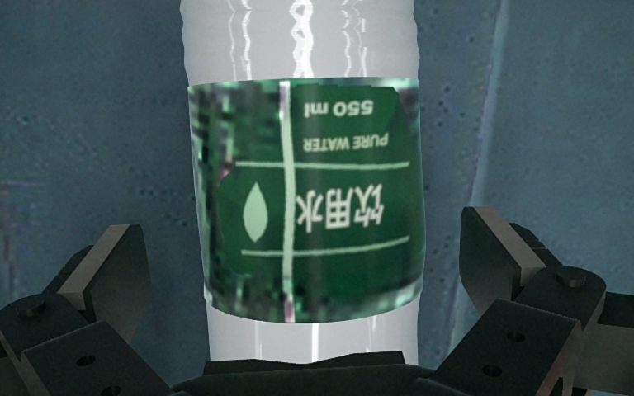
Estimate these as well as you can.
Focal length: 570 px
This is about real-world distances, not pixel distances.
Please give distance of the point at (350, 93) from the point at (603, 145). -> About 113 mm
If I'm looking through this camera, how far away is the point at (485, 208)? -> About 141 mm
Estimate the distance from the camera to the point at (603, 145). -> About 198 mm
